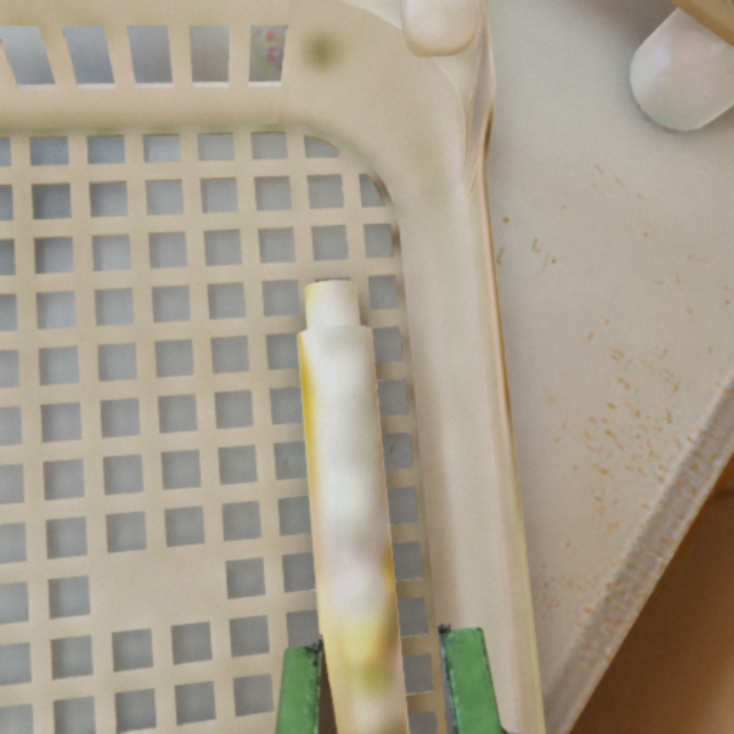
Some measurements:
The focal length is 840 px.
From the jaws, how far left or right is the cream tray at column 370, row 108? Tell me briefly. 1 millimeter to the left, more or less.
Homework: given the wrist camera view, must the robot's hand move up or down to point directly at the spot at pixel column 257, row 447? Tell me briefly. That's a move up.
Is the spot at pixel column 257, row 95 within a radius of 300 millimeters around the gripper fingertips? yes
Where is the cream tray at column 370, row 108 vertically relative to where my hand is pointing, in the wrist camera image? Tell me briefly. Around 100 millimeters up, I think.
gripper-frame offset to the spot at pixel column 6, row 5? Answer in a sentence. Go 83 millimeters to the left, 122 millimeters up and 76 millimeters forward.
